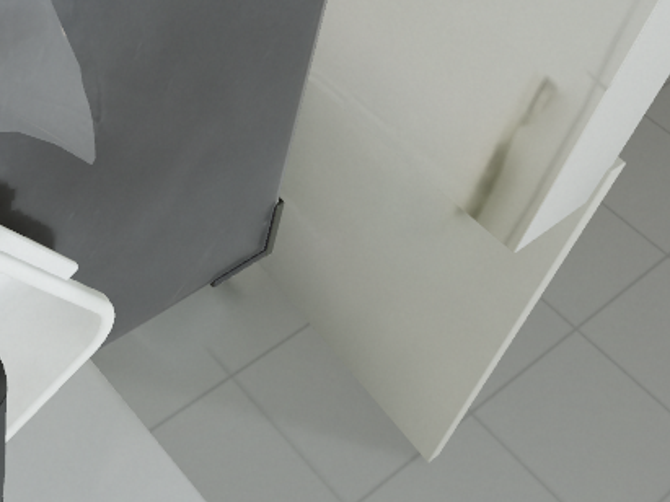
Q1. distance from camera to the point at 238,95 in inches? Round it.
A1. About 27 inches.

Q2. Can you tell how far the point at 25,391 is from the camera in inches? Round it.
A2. About 25 inches.

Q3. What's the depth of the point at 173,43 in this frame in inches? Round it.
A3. About 24 inches.

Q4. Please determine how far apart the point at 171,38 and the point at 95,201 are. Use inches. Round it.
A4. About 5 inches.

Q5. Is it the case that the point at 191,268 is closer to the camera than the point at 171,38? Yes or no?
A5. No.

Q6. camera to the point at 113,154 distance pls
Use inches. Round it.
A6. About 25 inches.

